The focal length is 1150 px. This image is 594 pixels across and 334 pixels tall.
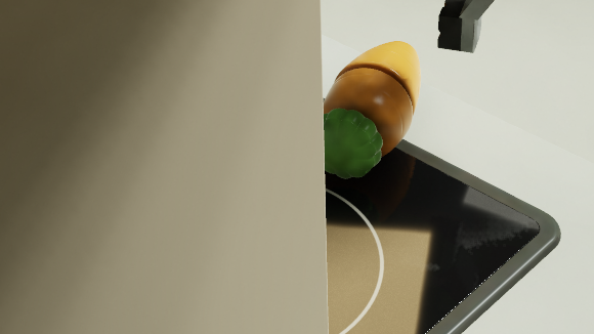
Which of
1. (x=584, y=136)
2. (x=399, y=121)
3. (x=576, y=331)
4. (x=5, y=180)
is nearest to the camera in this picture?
(x=5, y=180)

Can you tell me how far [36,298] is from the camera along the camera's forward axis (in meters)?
0.226

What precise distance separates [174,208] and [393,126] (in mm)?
241

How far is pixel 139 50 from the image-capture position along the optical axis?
0.715 feet

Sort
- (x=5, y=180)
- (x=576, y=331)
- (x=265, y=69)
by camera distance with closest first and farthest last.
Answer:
1. (x=5, y=180)
2. (x=265, y=69)
3. (x=576, y=331)

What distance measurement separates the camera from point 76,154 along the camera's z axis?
0.217 m

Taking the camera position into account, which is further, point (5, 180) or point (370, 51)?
point (370, 51)

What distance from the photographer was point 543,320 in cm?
42.9

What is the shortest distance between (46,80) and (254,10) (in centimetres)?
5.3

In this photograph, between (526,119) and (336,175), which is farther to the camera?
(526,119)

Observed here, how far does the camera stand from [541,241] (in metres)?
0.456

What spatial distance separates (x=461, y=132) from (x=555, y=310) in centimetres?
11.1

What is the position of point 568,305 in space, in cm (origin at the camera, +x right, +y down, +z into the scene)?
(10.1, 5.2, 43.4)

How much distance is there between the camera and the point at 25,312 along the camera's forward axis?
226mm

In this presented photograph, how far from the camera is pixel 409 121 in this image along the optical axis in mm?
488

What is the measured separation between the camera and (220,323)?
279 millimetres

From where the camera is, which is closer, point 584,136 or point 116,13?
point 116,13

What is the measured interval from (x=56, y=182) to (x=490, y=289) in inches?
9.99

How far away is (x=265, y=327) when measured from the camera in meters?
0.296

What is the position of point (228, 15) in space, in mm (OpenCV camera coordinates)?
(-14, -31, 233)

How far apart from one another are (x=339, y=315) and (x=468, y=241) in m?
0.064

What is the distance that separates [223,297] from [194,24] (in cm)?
7.7

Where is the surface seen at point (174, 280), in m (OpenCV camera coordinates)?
(-0.027, 0.025, 0.258)
